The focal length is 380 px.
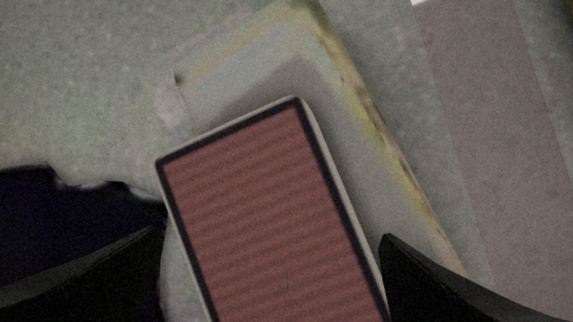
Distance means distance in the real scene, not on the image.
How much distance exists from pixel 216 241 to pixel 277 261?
0.103 feet

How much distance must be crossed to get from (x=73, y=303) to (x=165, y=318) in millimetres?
169

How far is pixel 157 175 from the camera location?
190 millimetres

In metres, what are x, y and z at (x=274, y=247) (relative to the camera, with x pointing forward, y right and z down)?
(0.177, -0.006, 0.040)

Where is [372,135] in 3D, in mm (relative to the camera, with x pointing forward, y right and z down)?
(176, 40, -12)

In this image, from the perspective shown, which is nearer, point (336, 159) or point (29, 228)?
point (336, 159)

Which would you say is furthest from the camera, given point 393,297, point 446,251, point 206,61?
point 206,61

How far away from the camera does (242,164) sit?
18.0 centimetres

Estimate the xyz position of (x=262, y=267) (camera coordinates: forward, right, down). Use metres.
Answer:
(0.178, -0.011, 0.049)

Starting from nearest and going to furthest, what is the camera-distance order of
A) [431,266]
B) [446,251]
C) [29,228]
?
1. [431,266]
2. [446,251]
3. [29,228]

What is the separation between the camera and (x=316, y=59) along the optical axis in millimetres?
182

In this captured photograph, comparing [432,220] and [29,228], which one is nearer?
[432,220]

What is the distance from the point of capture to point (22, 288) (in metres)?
0.09

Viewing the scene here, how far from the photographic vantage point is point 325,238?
171 millimetres

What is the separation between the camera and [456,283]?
0.316 ft

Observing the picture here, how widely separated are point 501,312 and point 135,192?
224 mm

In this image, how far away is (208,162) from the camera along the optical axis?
18.4 centimetres

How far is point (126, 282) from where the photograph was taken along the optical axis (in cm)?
12.3

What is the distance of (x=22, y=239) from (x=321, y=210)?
0.697 ft

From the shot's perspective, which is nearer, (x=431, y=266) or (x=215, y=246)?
(x=431, y=266)

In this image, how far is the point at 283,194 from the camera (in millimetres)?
176

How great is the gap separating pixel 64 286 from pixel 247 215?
9.6cm

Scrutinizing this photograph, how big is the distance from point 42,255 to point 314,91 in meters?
0.21
